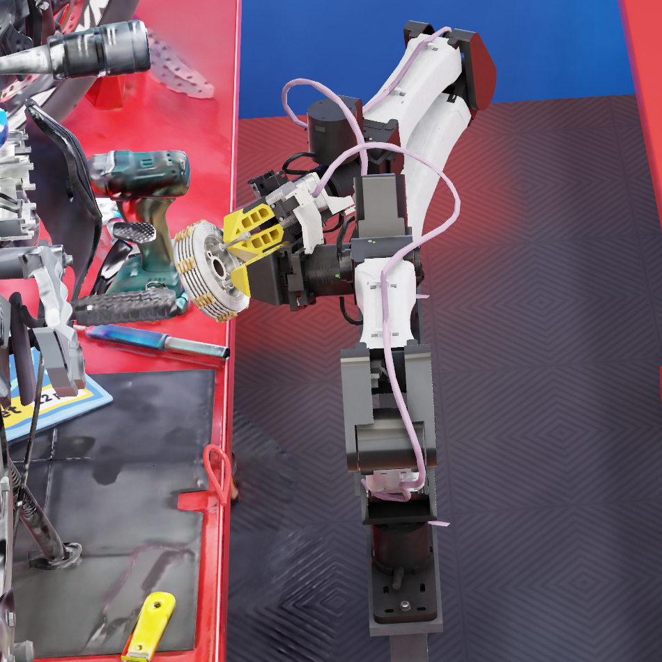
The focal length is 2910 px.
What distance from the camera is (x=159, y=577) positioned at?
10.710 feet

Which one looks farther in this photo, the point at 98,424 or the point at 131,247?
the point at 98,424

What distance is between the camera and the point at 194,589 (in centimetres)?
324.3

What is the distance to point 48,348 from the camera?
275.5cm

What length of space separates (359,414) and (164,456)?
58.7 centimetres

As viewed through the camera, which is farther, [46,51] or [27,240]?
[27,240]

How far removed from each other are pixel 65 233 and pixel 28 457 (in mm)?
580

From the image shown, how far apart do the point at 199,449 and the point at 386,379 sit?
562 millimetres

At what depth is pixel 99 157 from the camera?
360.1 cm

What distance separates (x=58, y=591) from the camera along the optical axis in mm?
3256

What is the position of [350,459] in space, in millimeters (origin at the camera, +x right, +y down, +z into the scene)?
(19, 129, 2918)

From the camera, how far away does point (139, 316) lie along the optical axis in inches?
124.80

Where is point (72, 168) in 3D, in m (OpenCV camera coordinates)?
(-0.298, -0.187, 3.354)

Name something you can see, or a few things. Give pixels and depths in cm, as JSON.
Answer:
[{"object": "blue handled screwdriver", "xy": [165, 340], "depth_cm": 361.4}, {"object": "yellow handled putty knife", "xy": [159, 609], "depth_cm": 320.1}]

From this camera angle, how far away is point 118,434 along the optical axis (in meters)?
3.49

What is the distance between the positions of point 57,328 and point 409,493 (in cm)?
44.2

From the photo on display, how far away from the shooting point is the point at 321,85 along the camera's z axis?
10.815 feet

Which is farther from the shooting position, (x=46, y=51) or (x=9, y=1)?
(x=9, y=1)
